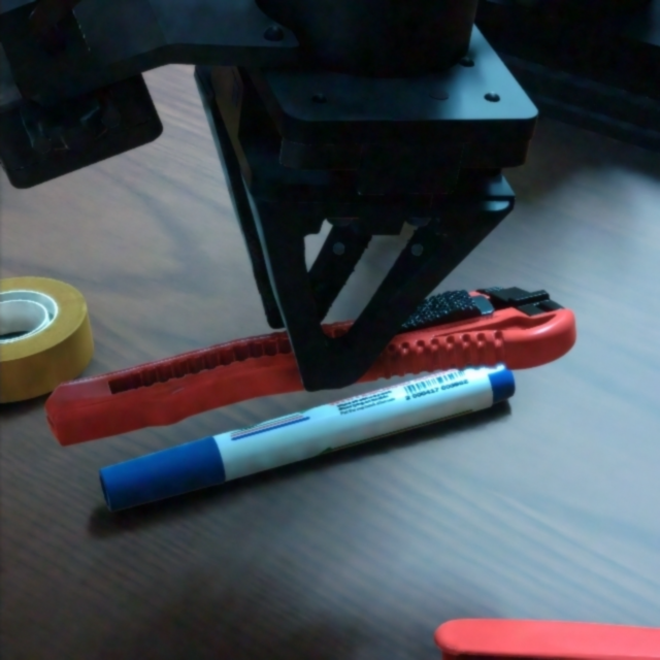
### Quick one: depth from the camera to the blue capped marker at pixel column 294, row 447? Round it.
~71 cm

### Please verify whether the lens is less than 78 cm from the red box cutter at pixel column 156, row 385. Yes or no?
Yes

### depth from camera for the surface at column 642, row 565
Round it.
~66 cm

